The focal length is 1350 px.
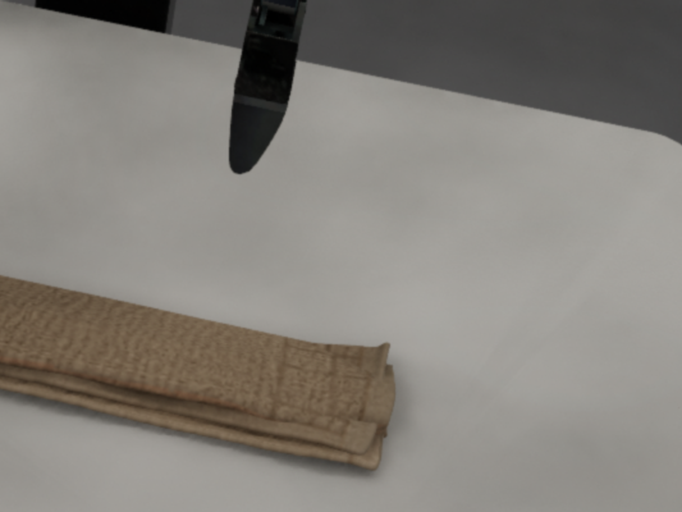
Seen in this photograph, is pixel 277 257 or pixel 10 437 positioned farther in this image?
pixel 277 257

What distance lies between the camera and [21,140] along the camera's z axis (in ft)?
3.14

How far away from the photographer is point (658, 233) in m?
1.03

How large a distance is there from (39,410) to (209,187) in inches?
10.06

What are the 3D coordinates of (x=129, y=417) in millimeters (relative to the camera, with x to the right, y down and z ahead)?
(-118, 90, 757)

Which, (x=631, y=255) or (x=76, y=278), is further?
(x=631, y=255)

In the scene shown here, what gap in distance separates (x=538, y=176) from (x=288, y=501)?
0.42 meters

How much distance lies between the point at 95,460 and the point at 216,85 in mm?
420

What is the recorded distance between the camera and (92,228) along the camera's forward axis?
2.931 ft

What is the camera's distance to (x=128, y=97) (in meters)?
1.03

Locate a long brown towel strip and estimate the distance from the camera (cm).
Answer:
(346,407), 78.0 cm

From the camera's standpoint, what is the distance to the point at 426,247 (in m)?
0.95

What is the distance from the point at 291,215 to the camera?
0.95 meters

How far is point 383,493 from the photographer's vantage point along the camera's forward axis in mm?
757

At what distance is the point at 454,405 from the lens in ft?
2.72

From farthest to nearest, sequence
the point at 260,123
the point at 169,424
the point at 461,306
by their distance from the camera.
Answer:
the point at 461,306 > the point at 169,424 > the point at 260,123

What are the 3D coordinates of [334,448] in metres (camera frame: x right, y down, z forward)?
(-0.004, 0.109, 0.767)

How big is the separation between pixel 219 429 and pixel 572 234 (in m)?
0.36
